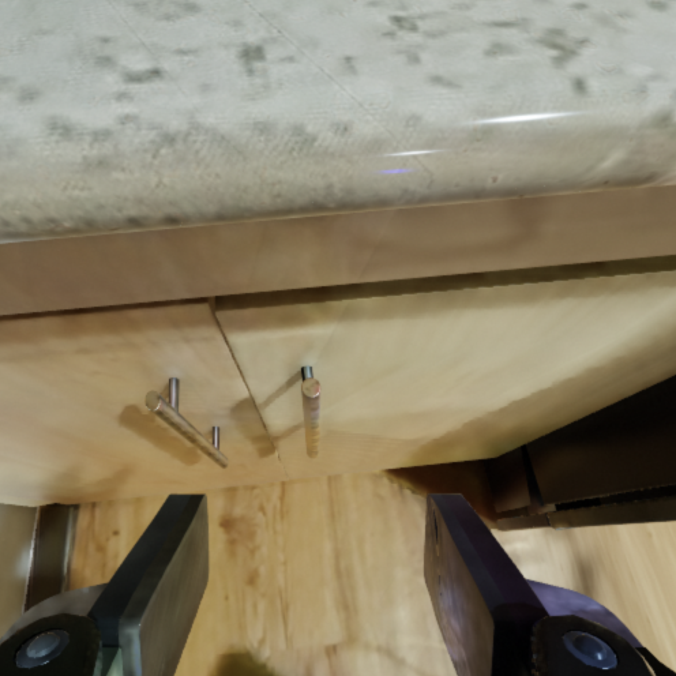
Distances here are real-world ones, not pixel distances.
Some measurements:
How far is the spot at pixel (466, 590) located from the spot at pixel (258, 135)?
9.3 centimetres
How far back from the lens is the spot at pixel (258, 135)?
8.8 centimetres
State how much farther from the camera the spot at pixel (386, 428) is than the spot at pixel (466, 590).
41.2 centimetres
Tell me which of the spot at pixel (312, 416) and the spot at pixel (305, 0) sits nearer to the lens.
the spot at pixel (305, 0)
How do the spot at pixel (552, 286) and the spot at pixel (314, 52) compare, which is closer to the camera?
the spot at pixel (314, 52)
